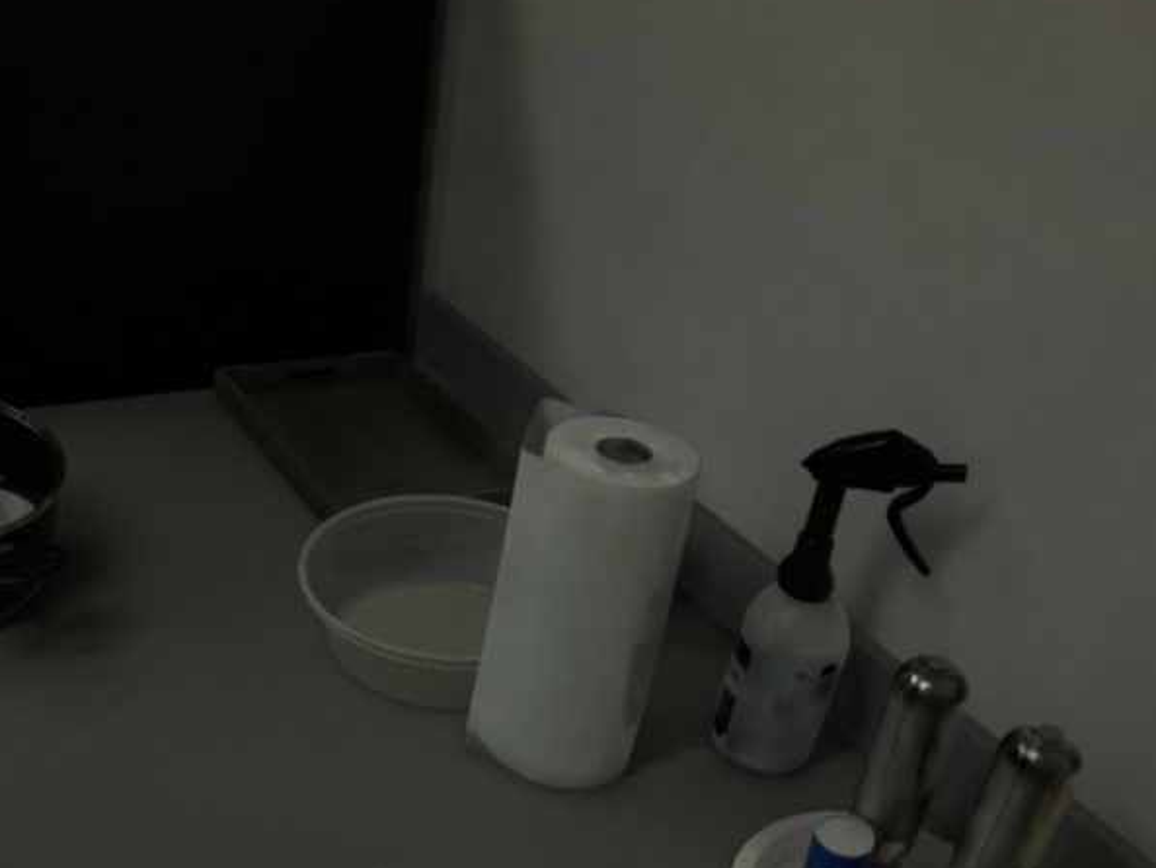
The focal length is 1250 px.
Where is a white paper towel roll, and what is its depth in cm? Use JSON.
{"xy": [618, 484], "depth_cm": 86.4}
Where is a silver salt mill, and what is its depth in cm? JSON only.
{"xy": [913, 714], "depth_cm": 82.4}
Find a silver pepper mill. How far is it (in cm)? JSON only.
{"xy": [1024, 759], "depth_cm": 76.9}
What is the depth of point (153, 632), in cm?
110.9
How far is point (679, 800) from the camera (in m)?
1.011
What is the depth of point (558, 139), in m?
1.383
